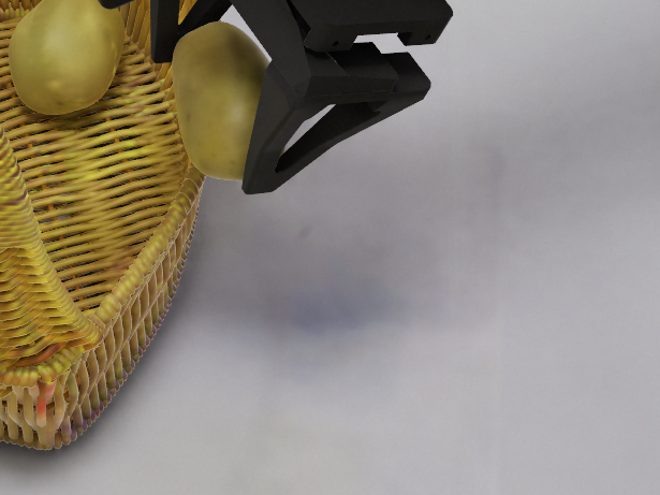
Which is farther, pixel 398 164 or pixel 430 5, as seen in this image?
pixel 398 164

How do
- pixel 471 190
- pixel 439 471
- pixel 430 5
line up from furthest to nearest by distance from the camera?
1. pixel 471 190
2. pixel 439 471
3. pixel 430 5

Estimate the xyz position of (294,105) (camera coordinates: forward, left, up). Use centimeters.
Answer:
(90.4, 1.3, 5.0)

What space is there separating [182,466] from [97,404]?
4.3 centimetres

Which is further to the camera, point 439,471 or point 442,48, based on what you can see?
point 442,48

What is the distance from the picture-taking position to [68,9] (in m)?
1.095

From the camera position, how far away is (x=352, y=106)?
95.3 cm

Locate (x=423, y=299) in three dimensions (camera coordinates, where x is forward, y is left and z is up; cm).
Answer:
(109.3, -4.0, -2.2)

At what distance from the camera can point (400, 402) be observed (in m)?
1.066

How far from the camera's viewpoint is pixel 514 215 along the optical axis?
1.117 meters

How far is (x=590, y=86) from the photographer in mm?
1155

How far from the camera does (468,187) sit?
1124 mm

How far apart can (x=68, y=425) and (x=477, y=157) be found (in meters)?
0.227

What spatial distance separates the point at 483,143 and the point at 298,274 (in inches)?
4.24

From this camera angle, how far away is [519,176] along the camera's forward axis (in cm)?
112.8

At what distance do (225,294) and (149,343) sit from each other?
0.041 metres

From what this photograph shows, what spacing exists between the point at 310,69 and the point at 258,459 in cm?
21.5

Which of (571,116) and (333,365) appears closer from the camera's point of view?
(333,365)

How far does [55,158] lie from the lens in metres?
1.111

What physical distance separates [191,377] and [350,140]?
0.455ft

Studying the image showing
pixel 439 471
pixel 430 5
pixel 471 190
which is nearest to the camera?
pixel 430 5

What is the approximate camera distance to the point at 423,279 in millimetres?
1098

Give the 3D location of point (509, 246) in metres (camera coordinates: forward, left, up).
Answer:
(1.109, -0.078, 0.000)
